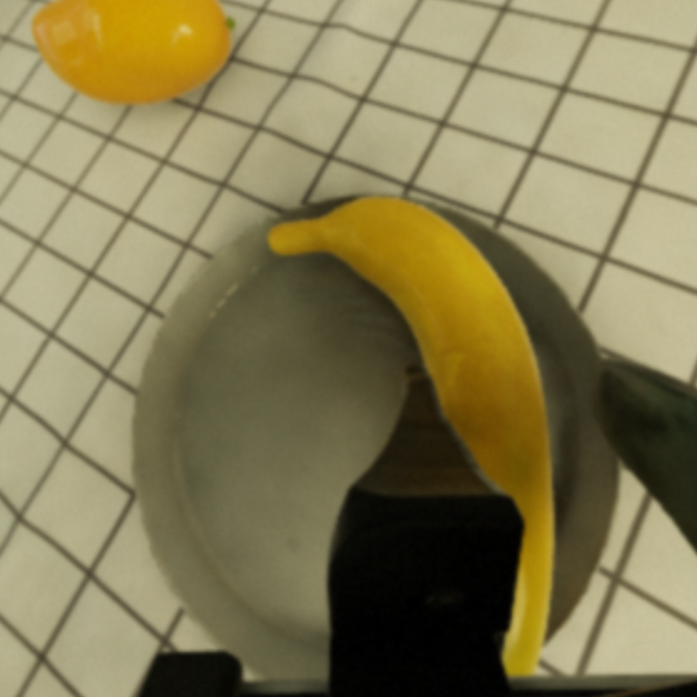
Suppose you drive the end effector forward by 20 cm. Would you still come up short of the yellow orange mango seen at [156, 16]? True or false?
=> false
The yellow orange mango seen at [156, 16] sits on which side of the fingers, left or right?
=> left
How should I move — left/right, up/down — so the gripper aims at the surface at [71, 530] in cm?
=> left by 18.3 cm, down by 10.1 cm
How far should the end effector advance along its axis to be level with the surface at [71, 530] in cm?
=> 3.4 cm
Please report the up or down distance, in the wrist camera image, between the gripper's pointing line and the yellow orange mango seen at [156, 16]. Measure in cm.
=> up by 13.4 cm
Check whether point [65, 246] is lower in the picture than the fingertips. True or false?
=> false
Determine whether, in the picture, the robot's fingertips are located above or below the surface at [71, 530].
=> above
